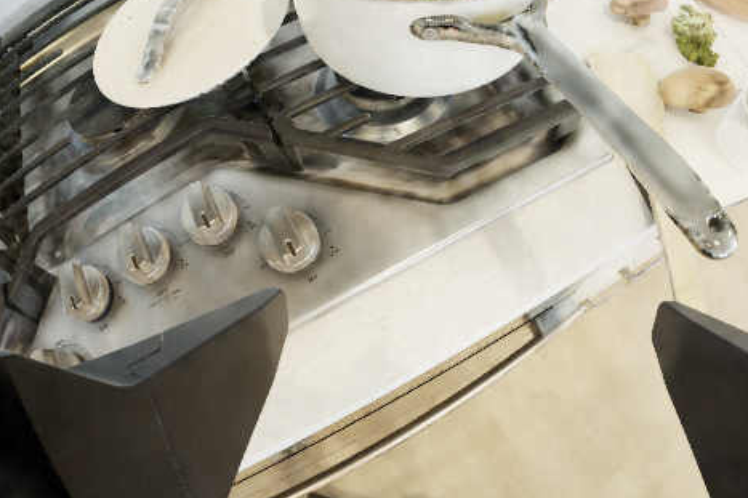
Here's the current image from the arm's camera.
Compute the up-down displacement of the cream pan lid seen at (221, 18) from the gripper's pointing axis in the gripper frame.
A: up 11.0 centimetres B: down 11.0 centimetres
A
Are the gripper fingertips closer than 10 centimetres to pixel (542, 253)?
A: No B: Yes
A
Would lining up on the stove knob seen at (201, 218) mean heading right?
A: No B: Yes
A
State the lateral offset of the hob grate seen at (285, 159) with respect to the gripper tips.
A: right 13.2 centimetres B: left 13.2 centimetres
B
Depth reading at the stove knob seen at (201, 218)?
A: 31.3 centimetres B: 100.9 centimetres C: 181.0 centimetres D: 56.2 centimetres
A
How far must the fingertips go to be at pixel (699, 308)?
A: 30.2 centimetres B: 52.5 centimetres
A
Does the cream pan lid seen at (221, 18) lie left or right of the jaws?
A: right B: left
B
